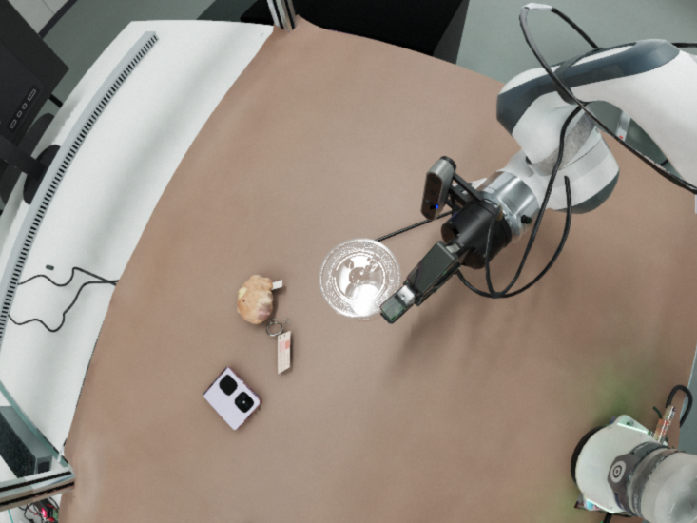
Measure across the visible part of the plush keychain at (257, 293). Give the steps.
Physical span ≈ 7.6 cm
Edge pixels: (247, 320), (264, 277)
Span in the image = sqrt((264 - 247)^2 + (320 - 277)^2) = 46 px
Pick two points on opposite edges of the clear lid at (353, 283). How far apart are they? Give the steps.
Physical span ≈ 10.1 cm
Edge pixels: (333, 310), (383, 244)
Span in the image = sqrt((383 - 333)^2 + (310 - 244)^2) = 83 px
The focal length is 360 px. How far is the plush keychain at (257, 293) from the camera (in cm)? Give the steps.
Distance = focal length * physical span / span in the image = 360 * 7.6 / 46 = 59.5 cm
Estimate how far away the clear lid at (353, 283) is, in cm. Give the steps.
Distance = focal length * physical span / span in the image = 360 * 10.1 / 83 = 43.8 cm
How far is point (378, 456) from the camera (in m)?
0.55
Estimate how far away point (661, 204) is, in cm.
63.5
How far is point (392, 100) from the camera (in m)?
0.69
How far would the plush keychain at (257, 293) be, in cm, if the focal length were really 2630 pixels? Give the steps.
Distance = focal length * physical span / span in the image = 2630 * 7.6 / 46 = 434.5 cm
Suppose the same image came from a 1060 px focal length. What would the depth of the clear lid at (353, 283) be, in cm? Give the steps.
Distance = focal length * physical span / span in the image = 1060 * 10.1 / 83 = 129.0 cm
